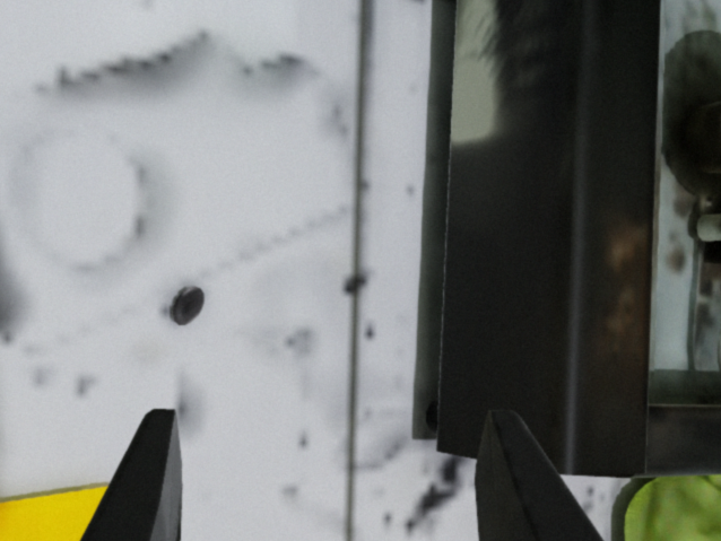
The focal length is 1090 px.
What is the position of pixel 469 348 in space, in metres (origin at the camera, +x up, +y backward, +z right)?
(-0.026, -0.371, 0.036)

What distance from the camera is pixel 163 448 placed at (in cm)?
11.7

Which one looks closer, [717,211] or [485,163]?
[485,163]

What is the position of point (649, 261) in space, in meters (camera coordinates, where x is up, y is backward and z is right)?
(0.003, -0.359, 0.093)

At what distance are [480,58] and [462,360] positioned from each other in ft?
0.341

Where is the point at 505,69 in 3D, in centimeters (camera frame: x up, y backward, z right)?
(6.7, -36.6, 4.8)

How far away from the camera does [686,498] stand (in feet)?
1.503

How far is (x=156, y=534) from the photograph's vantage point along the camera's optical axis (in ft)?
0.353

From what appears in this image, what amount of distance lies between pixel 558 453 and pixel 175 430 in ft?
0.758

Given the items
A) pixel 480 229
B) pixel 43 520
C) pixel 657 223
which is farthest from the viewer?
pixel 657 223

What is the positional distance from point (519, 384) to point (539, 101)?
0.298 ft

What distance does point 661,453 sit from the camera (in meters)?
0.362

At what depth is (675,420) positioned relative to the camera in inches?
14.42

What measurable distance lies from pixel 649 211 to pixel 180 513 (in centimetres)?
26.0

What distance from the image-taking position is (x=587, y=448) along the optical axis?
341mm

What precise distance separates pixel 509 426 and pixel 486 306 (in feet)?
0.799

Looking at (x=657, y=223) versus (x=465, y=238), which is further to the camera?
(x=657, y=223)

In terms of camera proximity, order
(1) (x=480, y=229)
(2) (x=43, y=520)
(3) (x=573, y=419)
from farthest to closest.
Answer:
(1) (x=480, y=229) → (3) (x=573, y=419) → (2) (x=43, y=520)

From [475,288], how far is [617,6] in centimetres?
10.2

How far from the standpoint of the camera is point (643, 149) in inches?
14.09

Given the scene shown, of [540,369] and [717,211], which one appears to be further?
[717,211]

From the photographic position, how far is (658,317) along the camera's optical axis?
1.484ft

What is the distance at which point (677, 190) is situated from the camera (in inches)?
18.14
